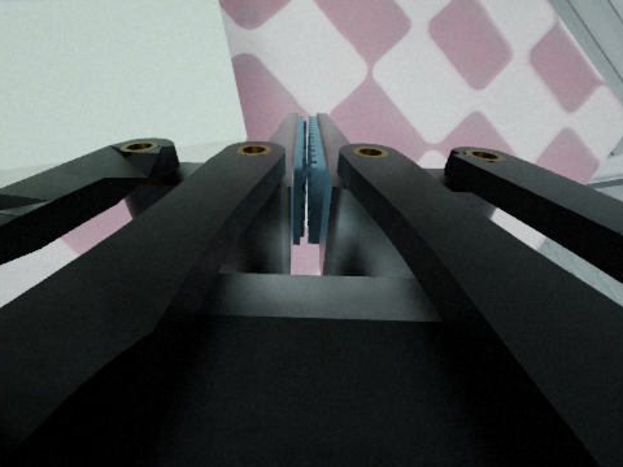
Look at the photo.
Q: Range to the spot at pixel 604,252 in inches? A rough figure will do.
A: Approximately 1 inch.
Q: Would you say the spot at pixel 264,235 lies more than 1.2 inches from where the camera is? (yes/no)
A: Yes.
